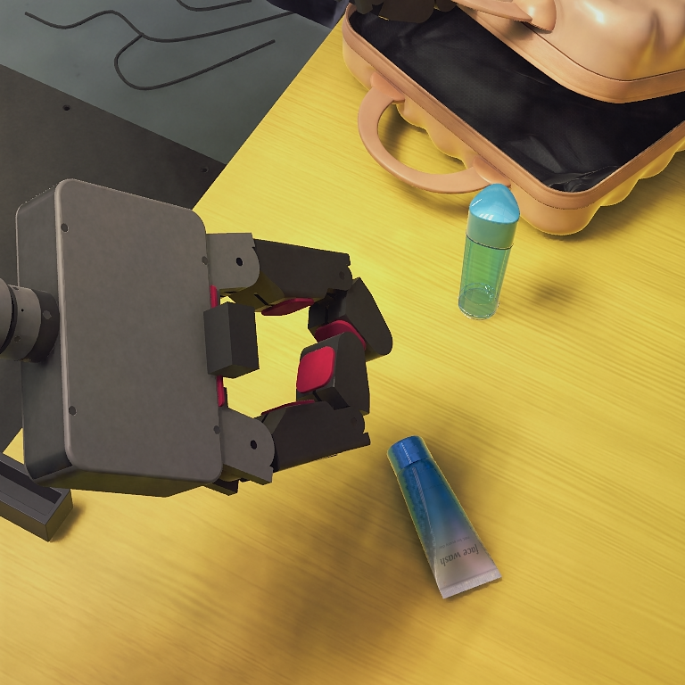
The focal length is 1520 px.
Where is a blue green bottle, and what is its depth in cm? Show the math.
Location: (480, 293)
Edges: (461, 272), (502, 281)
Apparent size = √((502 − 461)² + (281 − 272)²) = 42 px
Actual size ≈ 3.5 cm
Distance = focal length × actual size ÷ apparent size = 1520 × 3.5 ÷ 42 = 126.7 cm
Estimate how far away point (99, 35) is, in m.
2.515
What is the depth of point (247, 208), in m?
1.366
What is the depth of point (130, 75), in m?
2.466
